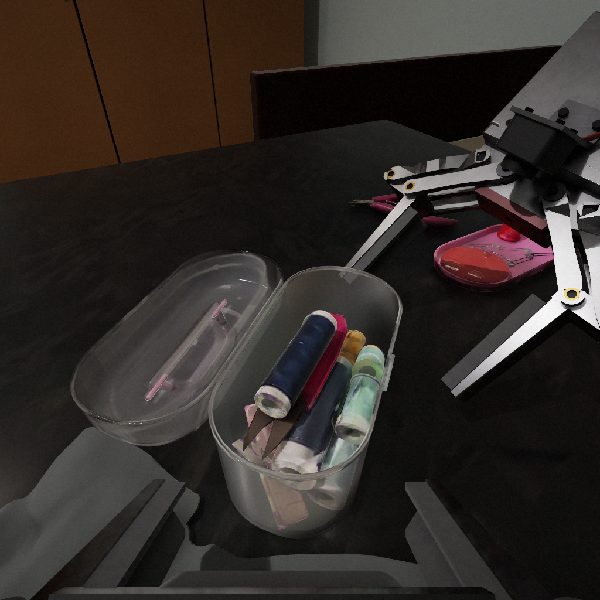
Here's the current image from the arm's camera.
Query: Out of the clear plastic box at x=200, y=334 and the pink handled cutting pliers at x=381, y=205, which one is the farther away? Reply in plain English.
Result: The farther one is the pink handled cutting pliers.
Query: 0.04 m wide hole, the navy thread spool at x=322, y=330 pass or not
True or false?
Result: true
